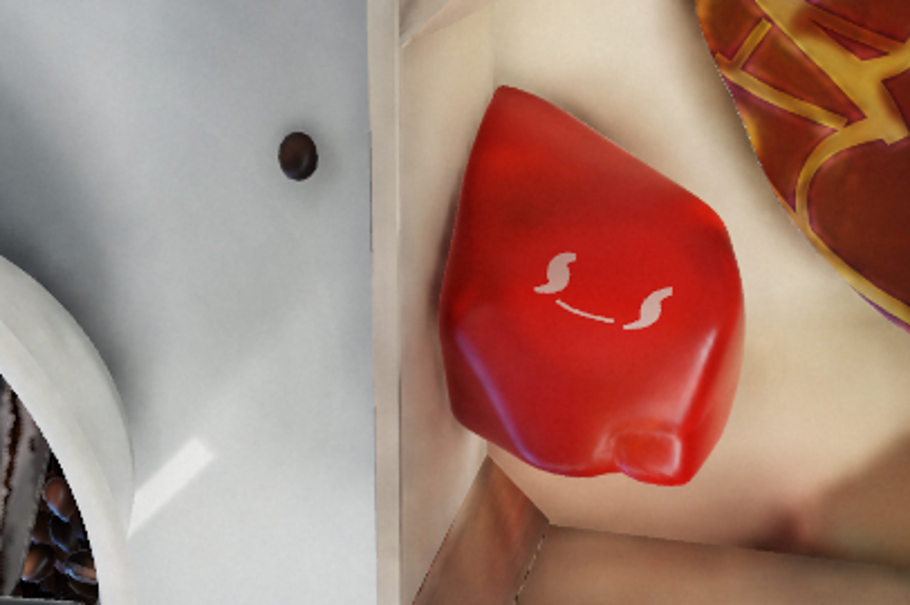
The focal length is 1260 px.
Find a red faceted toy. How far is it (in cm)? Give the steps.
Location: (534, 294)
Opposite edges: (563, 474), (626, 150)
Size in the image = sqrt((626 - 563)^2 + (474 - 150)^2) = 330 px
Real size: about 5.6 cm
Distance = focal length * real size / size in the image = 1260 * 5.6 / 330 = 21.4 cm
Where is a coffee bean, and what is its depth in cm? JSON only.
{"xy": [296, 169], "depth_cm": 25.0}
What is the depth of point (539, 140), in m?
0.22
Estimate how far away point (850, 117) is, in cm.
21.5
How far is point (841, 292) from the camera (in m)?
0.24
